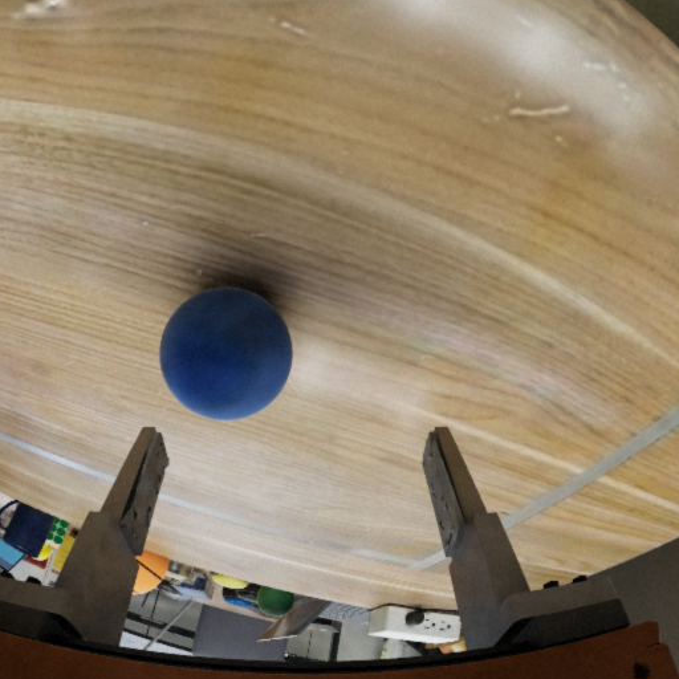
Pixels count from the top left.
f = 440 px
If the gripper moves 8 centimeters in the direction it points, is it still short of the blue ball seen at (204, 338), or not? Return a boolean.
false
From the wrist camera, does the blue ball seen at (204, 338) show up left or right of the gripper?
I'm going with left.
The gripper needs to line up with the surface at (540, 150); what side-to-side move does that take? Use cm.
Should be 8 centimeters to the right.
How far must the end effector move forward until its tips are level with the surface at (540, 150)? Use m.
Something like 0.04 meters.
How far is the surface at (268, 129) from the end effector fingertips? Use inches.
I estimate 4 inches.
